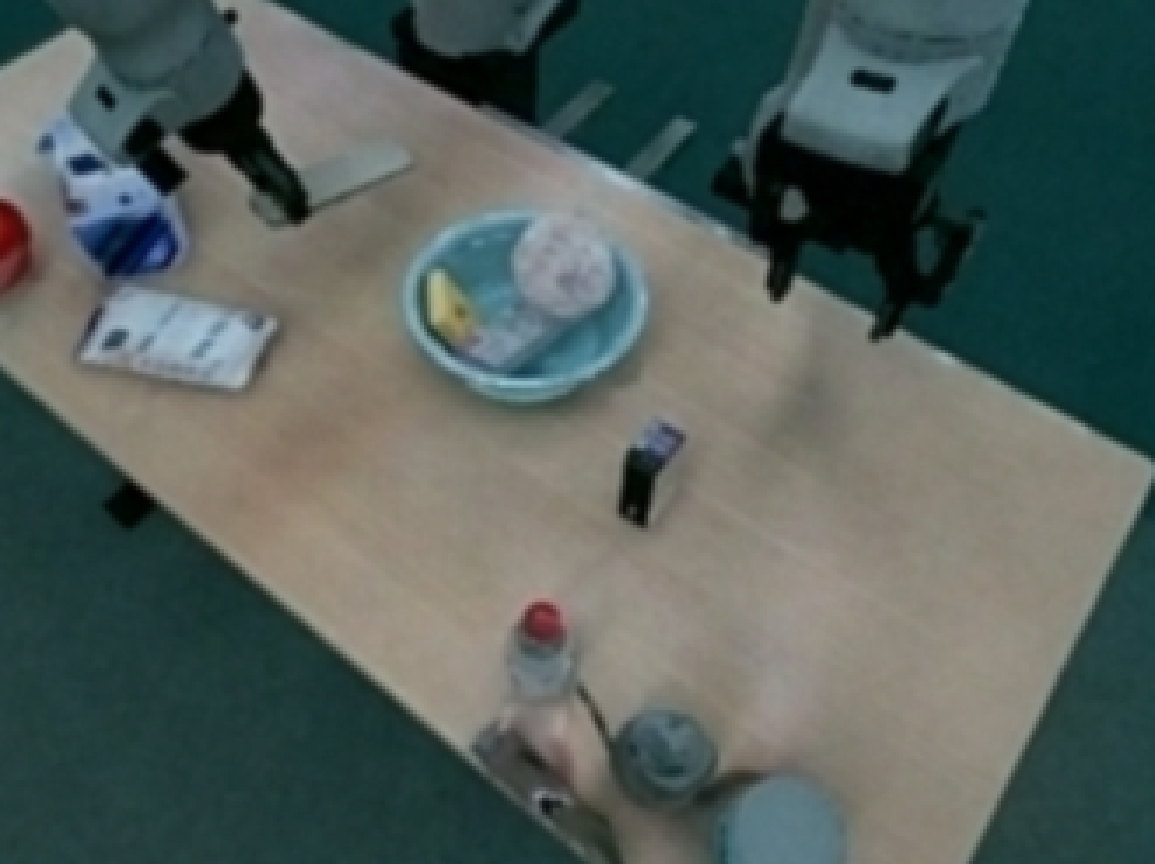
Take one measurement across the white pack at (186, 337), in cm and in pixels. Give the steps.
Real span ≈ 19.1 cm
Opposite edges: (87, 321), (262, 350)
Apparent span = √((262 - 87)² + (350 - 321)²) = 177 px
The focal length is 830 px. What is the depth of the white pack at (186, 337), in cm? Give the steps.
Depth = focal length × real span / apparent span = 830 × 19.1 / 177 = 89.6 cm
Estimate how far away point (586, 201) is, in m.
0.978
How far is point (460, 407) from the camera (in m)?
0.832
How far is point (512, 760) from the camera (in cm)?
64.4
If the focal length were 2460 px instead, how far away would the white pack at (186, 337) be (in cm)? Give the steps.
Depth = focal length × real span / apparent span = 2460 × 19.1 / 177 = 265.5 cm
